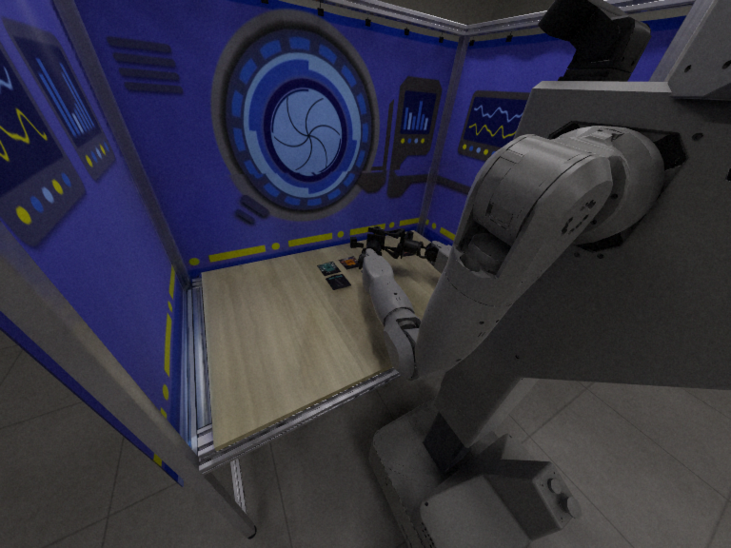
Where along the depth axis is the spot at pixel [69, 424], counting from the camera? 1209 mm.
How far is the spot at pixel [104, 476] from where the picture was taken? 1065 mm.
What's the z-distance of the spot at pixel [159, 525] from the camera? 960 mm.
Camera-to-spot at pixel [601, 377] range? 395 mm.
